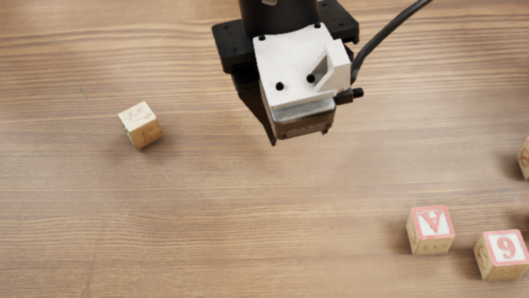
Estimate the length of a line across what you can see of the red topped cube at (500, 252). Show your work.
Physical size ~ 4.0 cm
Edges: (499, 231), (503, 279)
Size in pixels = sqrt((503 - 499)**2 + (279 - 231)**2) = 48 px
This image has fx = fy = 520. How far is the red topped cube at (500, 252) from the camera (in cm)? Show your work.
Depth = focal length * physical size / size in pixels = 520 * 4.0 / 48 = 43.3 cm
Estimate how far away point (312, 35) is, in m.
0.355
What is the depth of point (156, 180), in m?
0.509
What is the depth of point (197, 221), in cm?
47.8
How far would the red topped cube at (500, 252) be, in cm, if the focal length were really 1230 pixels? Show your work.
Depth = focal length * physical size / size in pixels = 1230 * 4.0 / 48 = 102.5 cm
